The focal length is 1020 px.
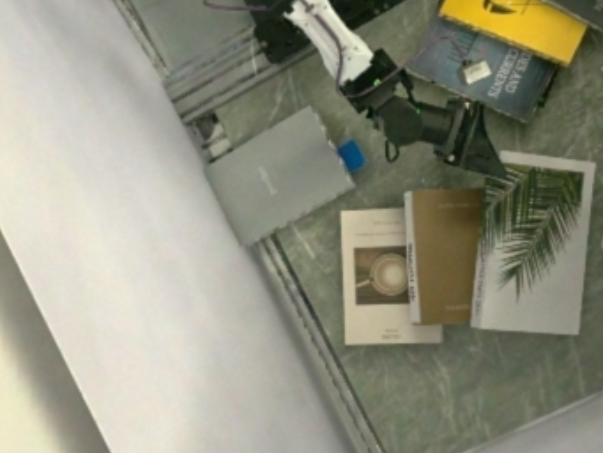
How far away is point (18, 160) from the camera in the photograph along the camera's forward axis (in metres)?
1.025

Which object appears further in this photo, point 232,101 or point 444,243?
point 232,101

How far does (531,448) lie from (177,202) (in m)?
0.619

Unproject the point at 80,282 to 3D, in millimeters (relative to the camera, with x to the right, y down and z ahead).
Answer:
(-222, 56, 1010)

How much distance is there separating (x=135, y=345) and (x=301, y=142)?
28.00 inches

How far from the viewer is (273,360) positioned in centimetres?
156.5

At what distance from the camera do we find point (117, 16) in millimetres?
1792

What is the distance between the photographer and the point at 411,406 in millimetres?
1690

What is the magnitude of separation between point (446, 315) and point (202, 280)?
1.369 ft

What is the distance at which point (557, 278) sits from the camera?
5.223ft

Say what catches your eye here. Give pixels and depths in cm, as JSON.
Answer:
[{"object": "yellow book", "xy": [522, 29], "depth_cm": 163.0}, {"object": "large white book", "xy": [536, 230], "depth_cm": 157.5}, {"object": "light grey book", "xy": [257, 177], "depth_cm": 171.6}]

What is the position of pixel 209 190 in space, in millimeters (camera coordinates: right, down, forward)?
(-157, -62, 1729)

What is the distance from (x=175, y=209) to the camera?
147.2 centimetres

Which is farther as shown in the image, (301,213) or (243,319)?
(301,213)

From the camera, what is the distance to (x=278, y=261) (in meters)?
1.761

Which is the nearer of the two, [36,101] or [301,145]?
[36,101]

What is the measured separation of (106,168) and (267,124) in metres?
0.532

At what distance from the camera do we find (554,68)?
1.638 meters
